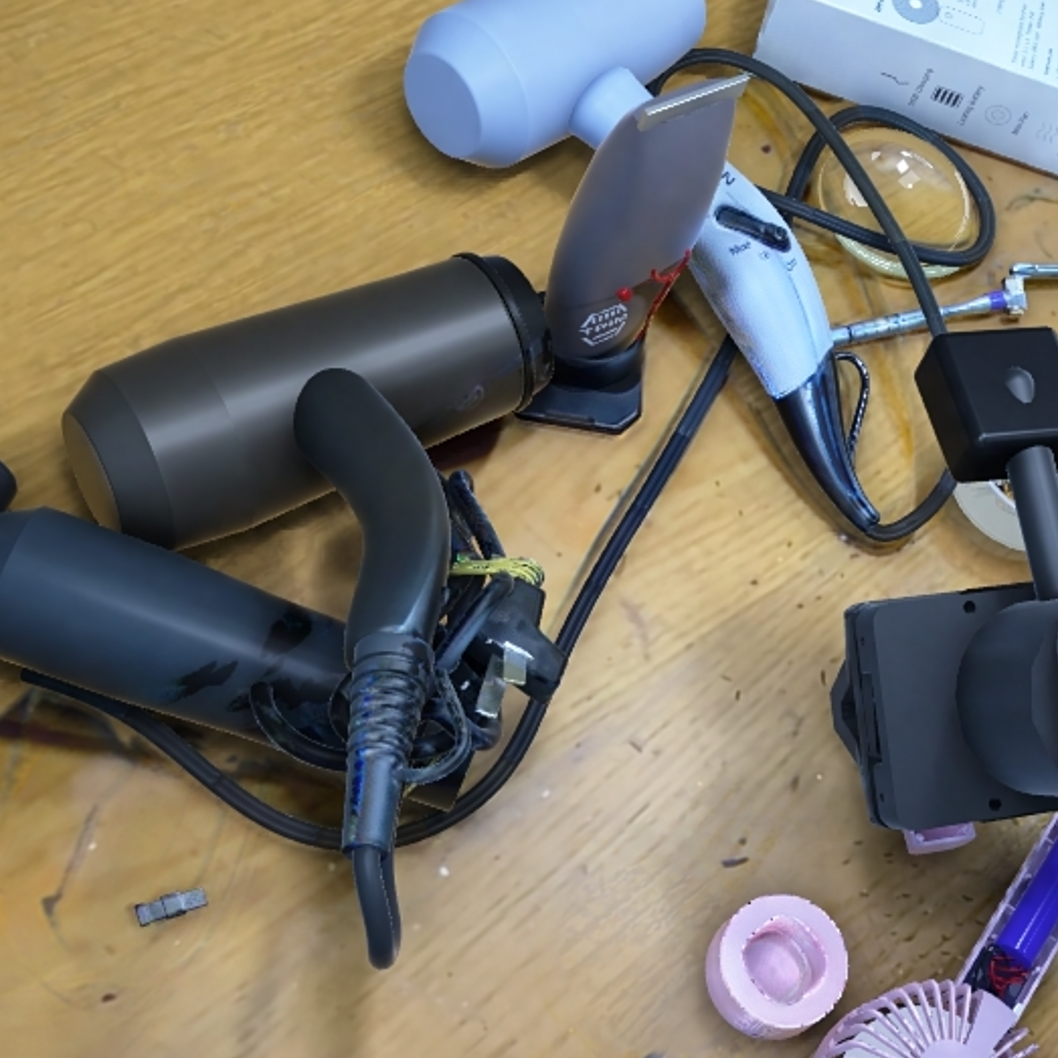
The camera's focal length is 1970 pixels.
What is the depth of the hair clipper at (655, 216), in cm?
67.2
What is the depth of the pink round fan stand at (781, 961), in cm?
60.7
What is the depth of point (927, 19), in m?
0.778
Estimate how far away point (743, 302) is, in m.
0.708
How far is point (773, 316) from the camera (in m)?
0.707
